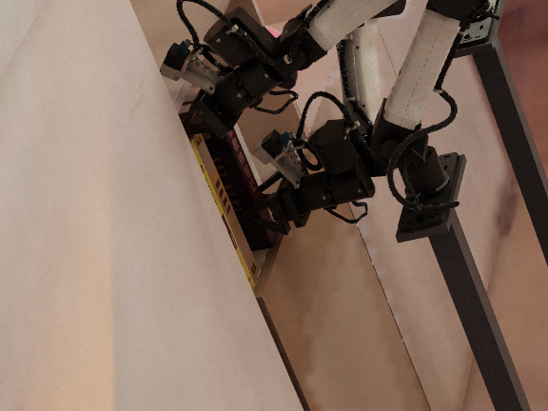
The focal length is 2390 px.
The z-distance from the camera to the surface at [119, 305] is 3.2 meters.
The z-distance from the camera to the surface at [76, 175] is 3.2 meters.
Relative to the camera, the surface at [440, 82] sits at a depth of 3.5 meters.
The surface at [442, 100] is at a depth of 4.9 meters.
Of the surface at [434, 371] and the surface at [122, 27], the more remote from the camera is the surface at [434, 371].
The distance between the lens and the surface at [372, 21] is 3.8 meters.
